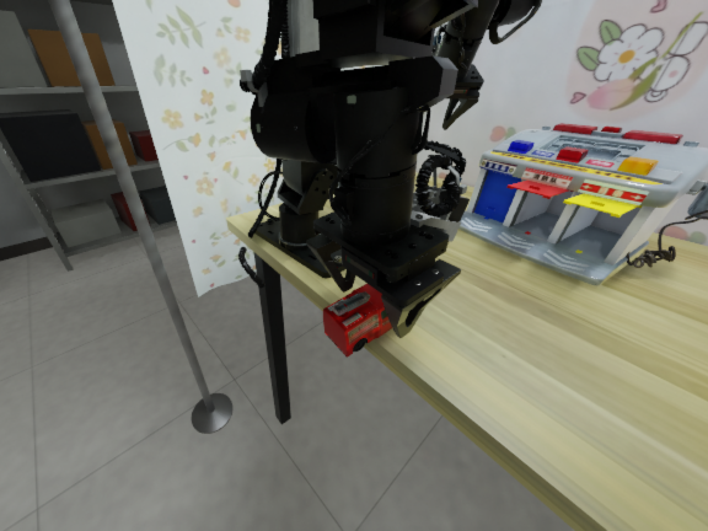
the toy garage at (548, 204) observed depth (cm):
59.6
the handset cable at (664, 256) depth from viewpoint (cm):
44.6
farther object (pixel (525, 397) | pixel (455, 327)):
pixel (455, 327)
